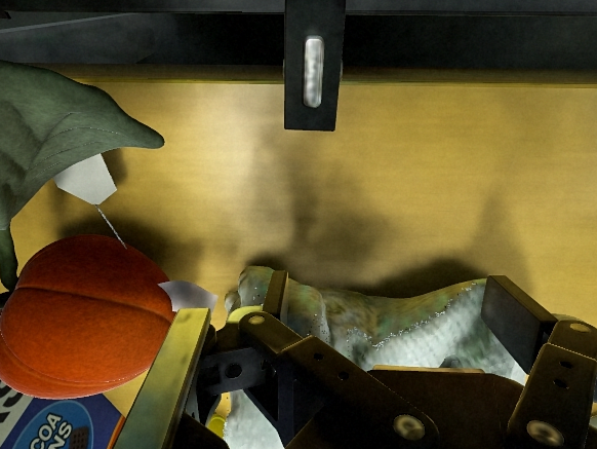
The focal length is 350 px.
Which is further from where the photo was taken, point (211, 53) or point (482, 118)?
point (211, 53)

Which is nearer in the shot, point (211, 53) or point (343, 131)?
point (343, 131)

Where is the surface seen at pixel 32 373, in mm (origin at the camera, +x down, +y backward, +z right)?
(58, -136, -104)

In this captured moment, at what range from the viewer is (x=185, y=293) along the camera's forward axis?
16.3 cm

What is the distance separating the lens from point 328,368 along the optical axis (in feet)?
0.277

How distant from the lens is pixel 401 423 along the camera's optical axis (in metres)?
0.069

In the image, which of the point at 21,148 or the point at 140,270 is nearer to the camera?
the point at 21,148

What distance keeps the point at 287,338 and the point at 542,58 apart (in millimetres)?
977

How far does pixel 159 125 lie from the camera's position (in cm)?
15.8

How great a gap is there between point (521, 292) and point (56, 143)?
0.575 feet

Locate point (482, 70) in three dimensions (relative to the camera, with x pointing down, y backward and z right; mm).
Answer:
(-73, -168, 87)

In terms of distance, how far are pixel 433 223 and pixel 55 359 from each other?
0.178 metres

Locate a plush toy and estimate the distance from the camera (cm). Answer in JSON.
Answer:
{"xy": [110, 299], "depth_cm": 14.3}

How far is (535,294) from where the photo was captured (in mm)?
207

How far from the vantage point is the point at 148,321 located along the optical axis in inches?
5.92

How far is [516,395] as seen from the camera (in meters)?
0.085

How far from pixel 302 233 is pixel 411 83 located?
88mm

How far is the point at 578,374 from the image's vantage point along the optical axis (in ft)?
0.270
